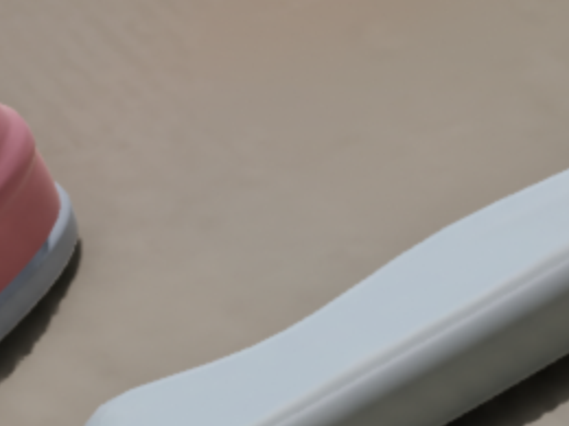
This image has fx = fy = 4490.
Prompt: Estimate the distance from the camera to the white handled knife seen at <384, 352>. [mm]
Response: Approx. 523 mm

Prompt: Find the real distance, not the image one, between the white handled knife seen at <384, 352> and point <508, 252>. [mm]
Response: Approx. 22 mm

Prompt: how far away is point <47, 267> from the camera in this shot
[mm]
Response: Approx. 573 mm

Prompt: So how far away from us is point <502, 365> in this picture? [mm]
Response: Approx. 525 mm

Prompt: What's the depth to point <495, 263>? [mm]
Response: Approx. 533 mm

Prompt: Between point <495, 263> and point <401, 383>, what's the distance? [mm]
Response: Approx. 23 mm

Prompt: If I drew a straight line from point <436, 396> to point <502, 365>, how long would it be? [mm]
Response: Approx. 9 mm

